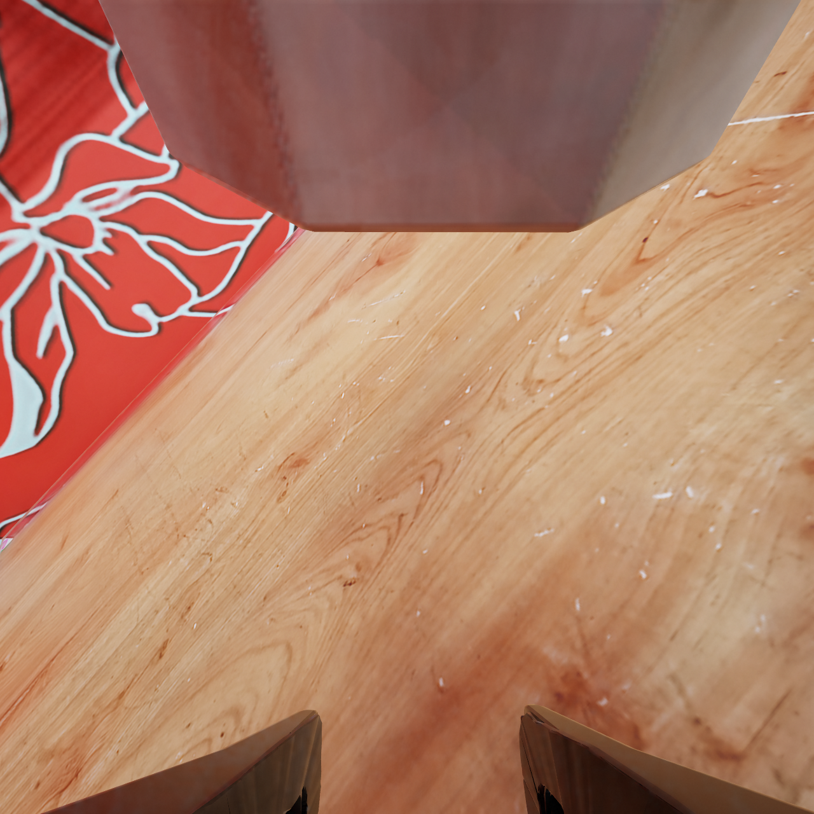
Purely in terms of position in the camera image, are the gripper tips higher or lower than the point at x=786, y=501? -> lower
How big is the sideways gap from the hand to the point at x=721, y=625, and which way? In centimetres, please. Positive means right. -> 8.0
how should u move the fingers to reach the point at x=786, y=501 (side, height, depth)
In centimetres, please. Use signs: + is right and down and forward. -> [10.3, -4.0, 3.9]
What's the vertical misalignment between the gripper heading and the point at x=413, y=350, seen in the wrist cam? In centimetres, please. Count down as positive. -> -10.8
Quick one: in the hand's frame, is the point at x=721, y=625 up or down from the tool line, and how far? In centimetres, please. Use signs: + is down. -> -0.9
